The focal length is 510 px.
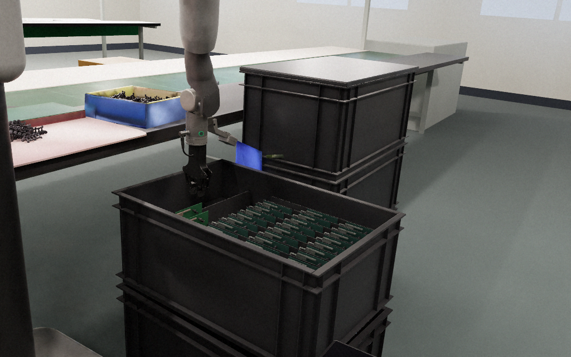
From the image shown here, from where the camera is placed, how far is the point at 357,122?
1.601 meters

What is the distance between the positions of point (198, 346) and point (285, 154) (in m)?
0.644

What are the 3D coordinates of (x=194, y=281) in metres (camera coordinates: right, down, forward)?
(-0.227, 0.258, 1.268)

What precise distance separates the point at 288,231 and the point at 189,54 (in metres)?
0.492

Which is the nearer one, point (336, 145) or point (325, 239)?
point (325, 239)

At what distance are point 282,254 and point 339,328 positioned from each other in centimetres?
22.8

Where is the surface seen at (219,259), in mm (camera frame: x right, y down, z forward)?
(-155, 189, 1193)

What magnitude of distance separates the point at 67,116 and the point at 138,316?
23.23 inches

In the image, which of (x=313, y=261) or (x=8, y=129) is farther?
(x=313, y=261)

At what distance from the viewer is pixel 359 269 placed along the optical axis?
1.215 metres

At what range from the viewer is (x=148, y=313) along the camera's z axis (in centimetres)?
141.7

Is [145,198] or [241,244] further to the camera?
[145,198]

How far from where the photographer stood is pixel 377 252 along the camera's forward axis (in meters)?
1.288

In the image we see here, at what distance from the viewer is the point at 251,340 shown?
3.919ft

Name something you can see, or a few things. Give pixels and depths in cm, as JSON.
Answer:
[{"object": "pink mat", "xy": [73, 134], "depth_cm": 128.2}]

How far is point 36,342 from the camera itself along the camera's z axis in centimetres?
125.4

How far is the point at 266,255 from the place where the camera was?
1.083m

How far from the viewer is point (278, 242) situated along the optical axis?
48.50 inches
